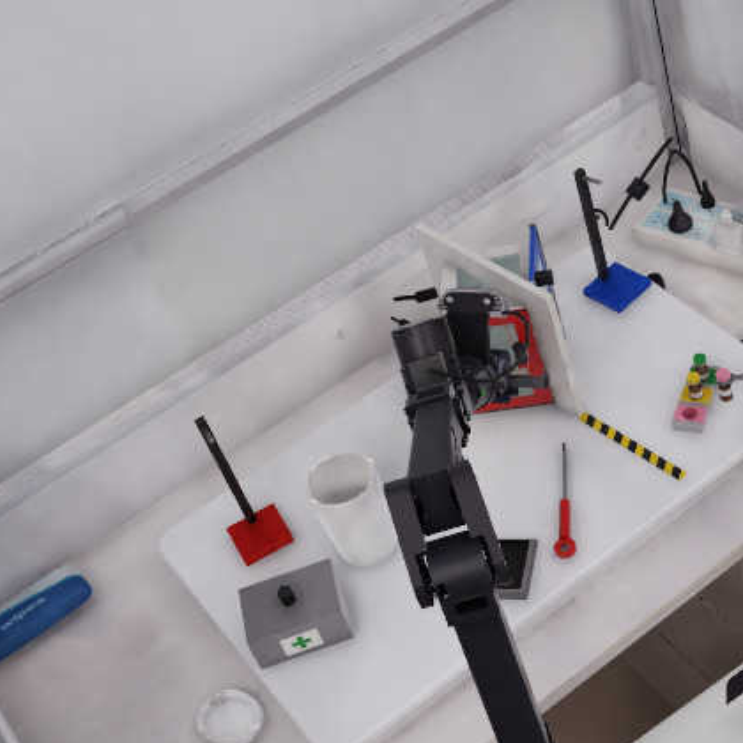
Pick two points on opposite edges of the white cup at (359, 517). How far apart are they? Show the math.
Actual span ≈ 14.0 cm
Endpoints: (329, 456), (381, 560)
Apparent span = √((381 − 329)² + (560 − 456)²) = 116 px
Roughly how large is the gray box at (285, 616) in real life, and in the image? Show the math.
Actual span ≈ 11.9 cm
Endpoints: (244, 631), (344, 596)
Apparent span = √((344 − 244)² + (631 − 596)²) = 106 px
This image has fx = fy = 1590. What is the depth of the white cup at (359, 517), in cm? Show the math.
Distance = focal length × actual span ÷ apparent span = 1590 × 14.0 ÷ 116 = 191.9 cm
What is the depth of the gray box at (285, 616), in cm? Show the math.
Distance = focal length × actual span ÷ apparent span = 1590 × 11.9 ÷ 106 = 178.5 cm
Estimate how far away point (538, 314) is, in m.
1.890
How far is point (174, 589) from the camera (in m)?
2.019
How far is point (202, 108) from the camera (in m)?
1.993
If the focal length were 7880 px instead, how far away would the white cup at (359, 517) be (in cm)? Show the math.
Distance = focal length × actual span ÷ apparent span = 7880 × 14.0 ÷ 116 = 951.0 cm
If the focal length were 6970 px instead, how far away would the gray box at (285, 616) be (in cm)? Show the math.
Distance = focal length × actual span ÷ apparent span = 6970 × 11.9 ÷ 106 = 782.5 cm
